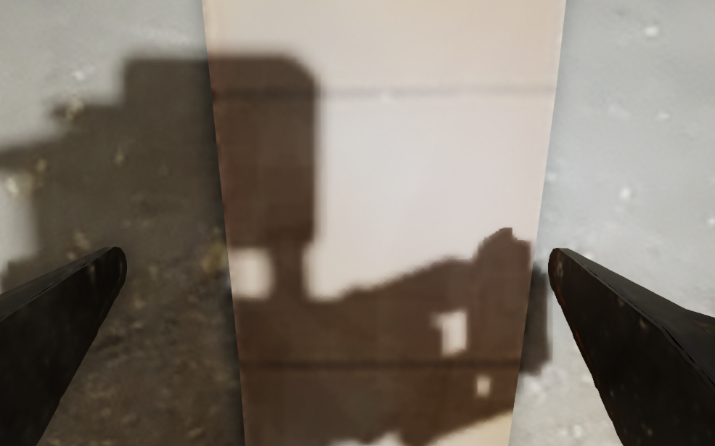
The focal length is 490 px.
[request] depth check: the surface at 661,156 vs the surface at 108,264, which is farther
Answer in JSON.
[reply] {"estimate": "surface at 661,156"}
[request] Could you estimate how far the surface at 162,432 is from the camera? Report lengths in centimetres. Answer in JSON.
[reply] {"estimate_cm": 13}
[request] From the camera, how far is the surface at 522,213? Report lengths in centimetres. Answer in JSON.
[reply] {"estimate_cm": 11}
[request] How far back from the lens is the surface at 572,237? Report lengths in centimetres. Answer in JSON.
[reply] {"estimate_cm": 12}
